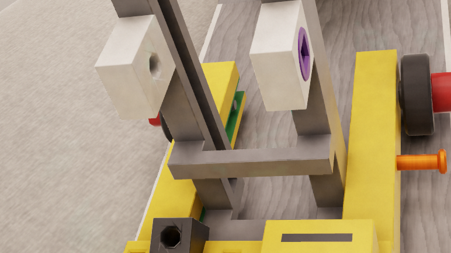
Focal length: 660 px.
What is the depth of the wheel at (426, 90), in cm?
23.3
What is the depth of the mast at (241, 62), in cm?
16.9
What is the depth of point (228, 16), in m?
0.33
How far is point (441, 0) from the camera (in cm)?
30.5
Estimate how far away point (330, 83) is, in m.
0.19
